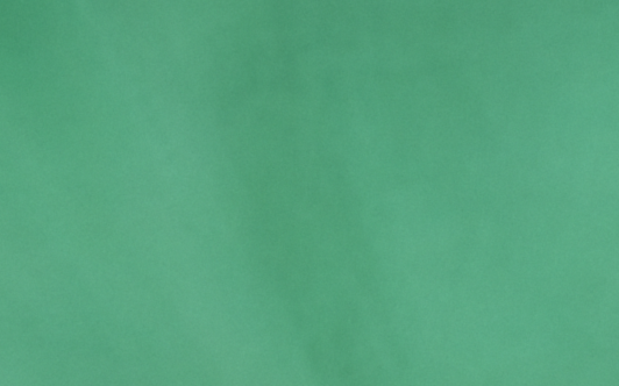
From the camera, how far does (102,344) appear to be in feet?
0.520

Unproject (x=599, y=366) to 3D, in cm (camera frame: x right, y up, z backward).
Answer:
(3.6, -2.1, -15.1)

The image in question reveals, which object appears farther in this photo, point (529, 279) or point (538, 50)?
point (529, 279)

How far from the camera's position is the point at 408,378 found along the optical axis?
156 mm

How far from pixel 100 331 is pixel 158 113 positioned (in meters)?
0.043

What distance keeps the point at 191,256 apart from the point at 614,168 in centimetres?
4.8

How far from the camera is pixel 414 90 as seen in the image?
0.399ft

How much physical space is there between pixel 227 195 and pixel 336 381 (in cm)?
3.4

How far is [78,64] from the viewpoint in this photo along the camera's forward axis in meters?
0.121

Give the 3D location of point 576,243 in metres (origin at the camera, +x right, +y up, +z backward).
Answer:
(0.029, -0.006, -0.135)

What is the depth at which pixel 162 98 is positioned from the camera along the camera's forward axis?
4.81 inches

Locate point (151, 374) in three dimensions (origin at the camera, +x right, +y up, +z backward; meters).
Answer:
(-0.021, -0.024, -0.162)

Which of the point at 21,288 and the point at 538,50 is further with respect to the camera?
the point at 21,288

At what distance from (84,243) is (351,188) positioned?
1.30 inches

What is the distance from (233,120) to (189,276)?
26 millimetres

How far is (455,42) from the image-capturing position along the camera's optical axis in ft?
0.384

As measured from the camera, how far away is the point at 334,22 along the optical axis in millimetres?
116

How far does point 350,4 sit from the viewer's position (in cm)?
11.5

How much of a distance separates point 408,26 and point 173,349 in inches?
2.35

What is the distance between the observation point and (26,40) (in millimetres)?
121
